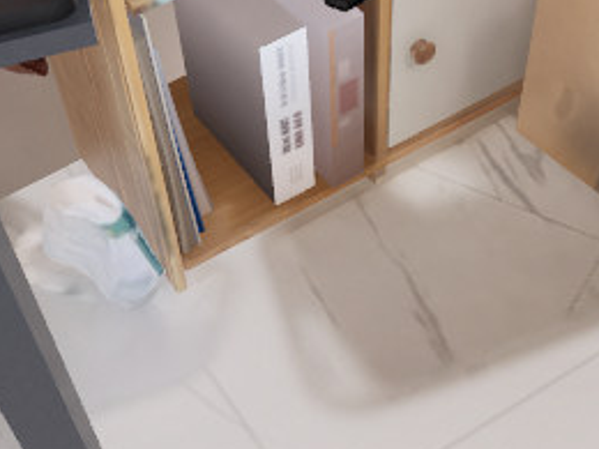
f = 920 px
Question: Camera-wise, the spot at pixel (296,206) or the spot at pixel (38,447), which is closer?
Answer: spot at pixel (38,447)

Question: The puzzle box at pixel (259,107) is how far from the camera, in cm? Roughly is fine. Just the number.
Answer: 88

Question: farther from camera: the spot at pixel (344,180) or the spot at pixel (5,378)?
Answer: spot at pixel (344,180)

Question: what depth is the spot at pixel (93,157) at
Give it in cm. Roughly is fine. Just the number.
Answer: 104

Question: What's the straight distance from the spot at pixel (95,219) over to the spot at pixel (61,201), in cm? Roughly is fine. Just the number.
Answer: 4

